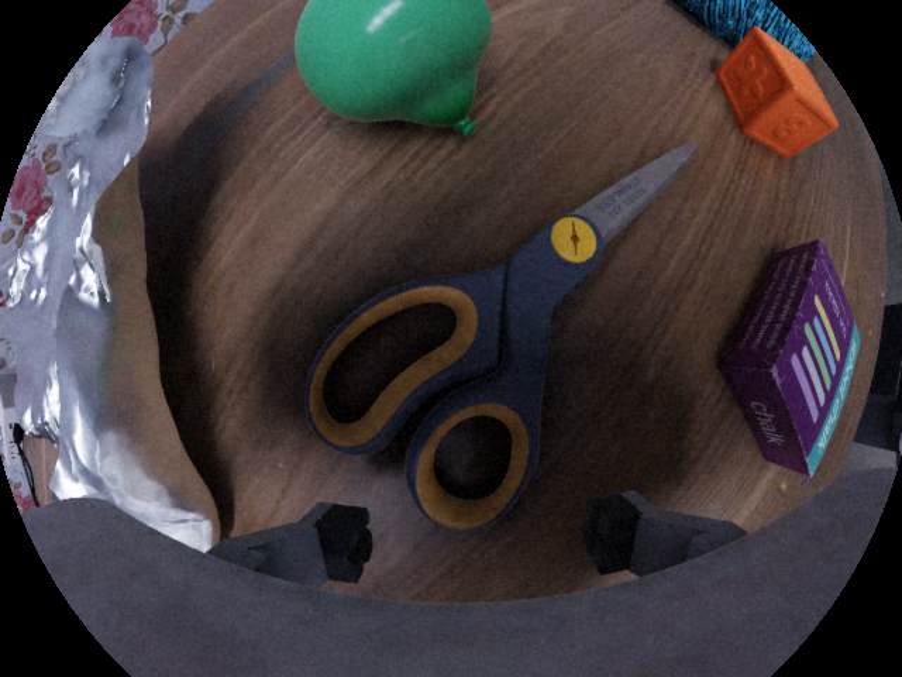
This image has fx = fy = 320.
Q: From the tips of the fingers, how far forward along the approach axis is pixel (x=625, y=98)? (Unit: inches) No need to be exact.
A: ~1 inch.
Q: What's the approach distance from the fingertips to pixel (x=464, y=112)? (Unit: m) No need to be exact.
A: ~0.01 meters.
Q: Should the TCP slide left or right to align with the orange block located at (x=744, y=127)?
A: Right.
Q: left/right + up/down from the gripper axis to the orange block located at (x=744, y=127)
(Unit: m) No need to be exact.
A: Move the gripper 0.16 meters right and 0.18 meters up.
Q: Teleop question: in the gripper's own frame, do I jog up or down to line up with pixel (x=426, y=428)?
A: To aim directly at pixel (x=426, y=428), the end effector must shift, in its own frame, up.
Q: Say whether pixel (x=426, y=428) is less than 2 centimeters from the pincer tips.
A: No.
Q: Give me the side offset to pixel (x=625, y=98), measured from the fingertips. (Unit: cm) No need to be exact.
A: Right: 8 centimeters.
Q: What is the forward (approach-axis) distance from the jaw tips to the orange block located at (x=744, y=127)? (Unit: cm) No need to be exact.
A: ~2 centimeters.
